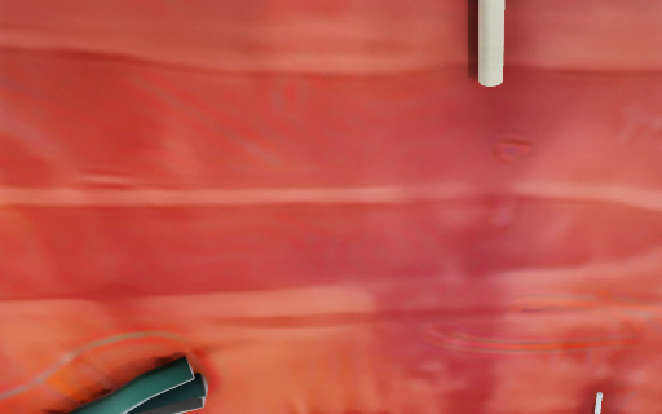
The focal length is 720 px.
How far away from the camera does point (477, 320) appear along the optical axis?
7.99 inches

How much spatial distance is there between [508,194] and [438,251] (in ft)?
0.08

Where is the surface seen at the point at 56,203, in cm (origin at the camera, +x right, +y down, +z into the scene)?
(-6.7, -0.1, 17.5)

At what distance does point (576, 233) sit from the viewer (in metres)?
0.19

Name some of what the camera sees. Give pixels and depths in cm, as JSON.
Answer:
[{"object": "white rod", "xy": [486, 60], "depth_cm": 15.2}]

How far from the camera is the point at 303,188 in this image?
17.5cm

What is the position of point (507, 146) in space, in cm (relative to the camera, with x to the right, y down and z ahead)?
(4.2, -1.4, 17.0)

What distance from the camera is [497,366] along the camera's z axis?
0.21 meters

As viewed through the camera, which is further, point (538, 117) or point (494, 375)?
point (494, 375)

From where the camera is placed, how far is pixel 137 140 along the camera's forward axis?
166 millimetres

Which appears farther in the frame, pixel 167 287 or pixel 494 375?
pixel 494 375

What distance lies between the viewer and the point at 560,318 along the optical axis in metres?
0.20

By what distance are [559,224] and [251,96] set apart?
0.278ft

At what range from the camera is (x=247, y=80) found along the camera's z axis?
6.23 inches

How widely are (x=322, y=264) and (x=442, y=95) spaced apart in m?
0.06

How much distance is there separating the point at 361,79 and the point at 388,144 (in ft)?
0.06

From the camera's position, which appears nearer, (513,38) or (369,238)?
(513,38)

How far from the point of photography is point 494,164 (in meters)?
0.17
